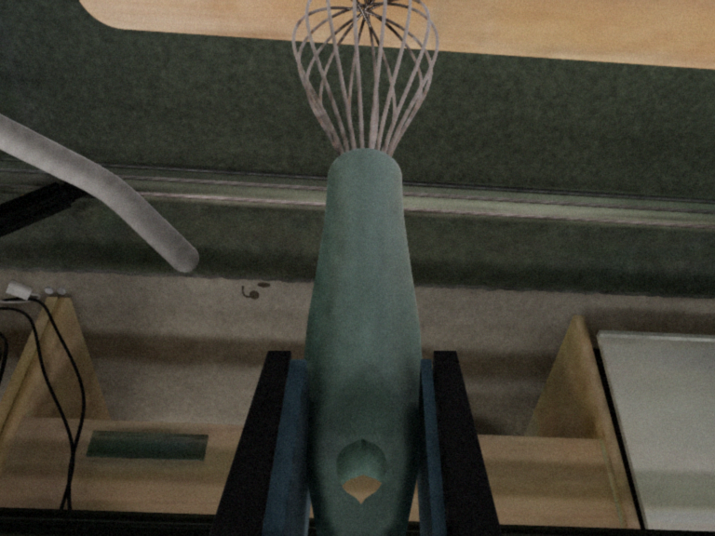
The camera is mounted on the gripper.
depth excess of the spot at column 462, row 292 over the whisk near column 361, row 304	4.9 feet.
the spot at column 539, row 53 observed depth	1.8 feet.
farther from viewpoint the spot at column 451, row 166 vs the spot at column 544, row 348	The spot at column 544, row 348.
